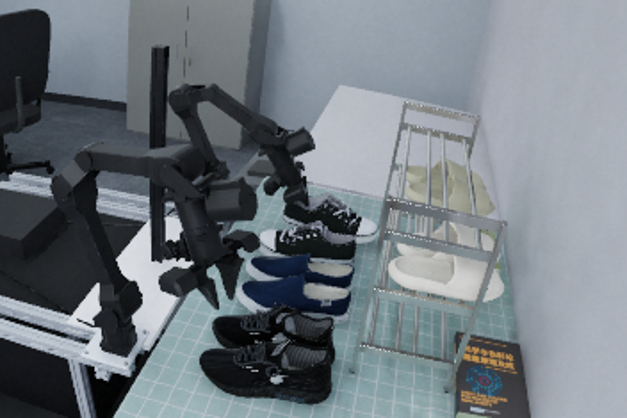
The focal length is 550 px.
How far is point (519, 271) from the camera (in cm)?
145.1
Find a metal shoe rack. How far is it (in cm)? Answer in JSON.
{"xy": [442, 216], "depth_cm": 93.1}
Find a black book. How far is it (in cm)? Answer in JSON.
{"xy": [497, 381], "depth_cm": 113.4}
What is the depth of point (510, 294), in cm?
147.6
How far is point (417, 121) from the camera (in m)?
2.640
